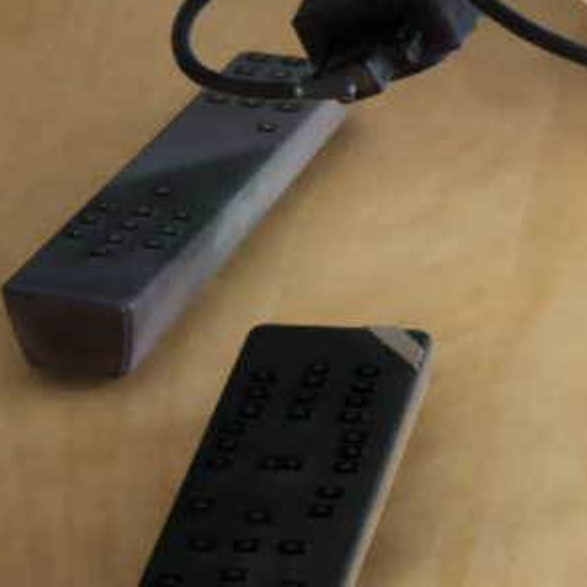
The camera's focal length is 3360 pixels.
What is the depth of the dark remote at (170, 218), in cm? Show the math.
True size: about 4.6 cm
Opposite edges: (117, 173), (223, 263)
Apparent size = sqrt((223 - 117)^2 + (263 - 173)^2) = 139 px
Distance from the camera = focal length * true size / apparent size = 3360 * 4.6 / 139 = 111.2 cm
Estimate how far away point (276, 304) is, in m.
1.033
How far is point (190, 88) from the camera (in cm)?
115.9
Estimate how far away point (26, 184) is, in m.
1.108
